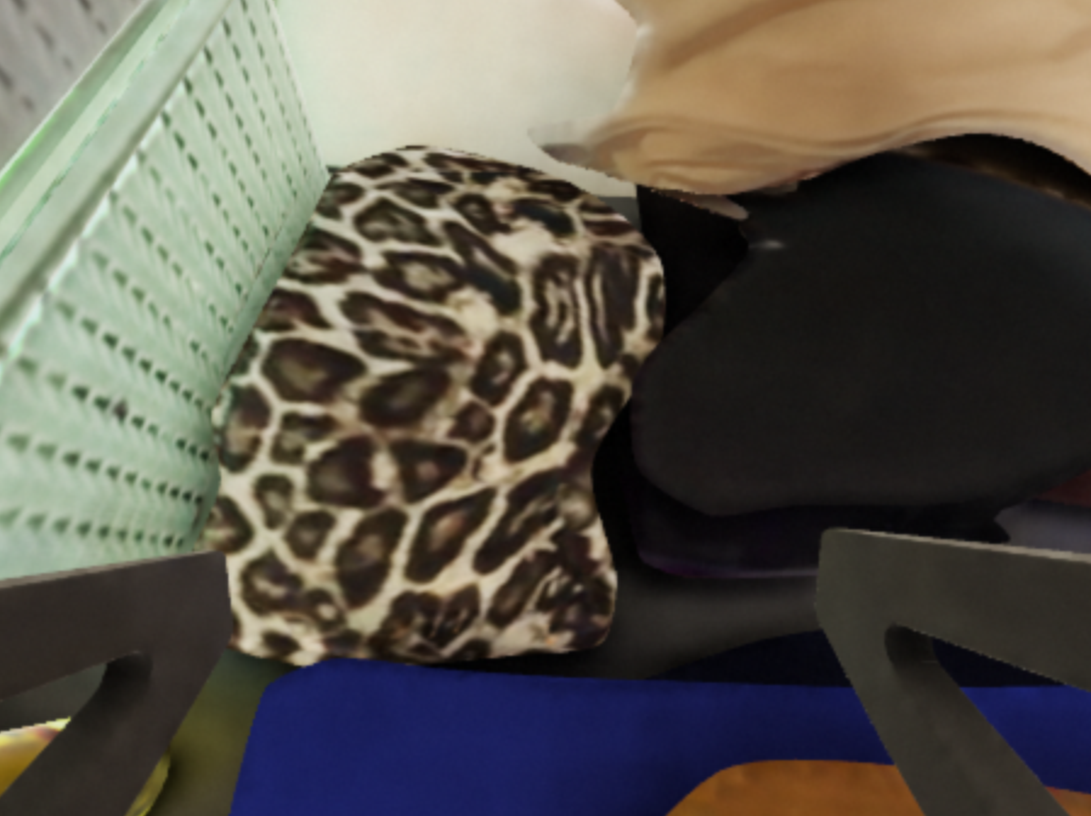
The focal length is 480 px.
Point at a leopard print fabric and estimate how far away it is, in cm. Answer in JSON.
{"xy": [336, 513], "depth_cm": 16.4}
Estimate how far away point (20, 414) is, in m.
0.12
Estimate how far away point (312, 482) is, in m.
0.17
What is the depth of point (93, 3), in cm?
12.3
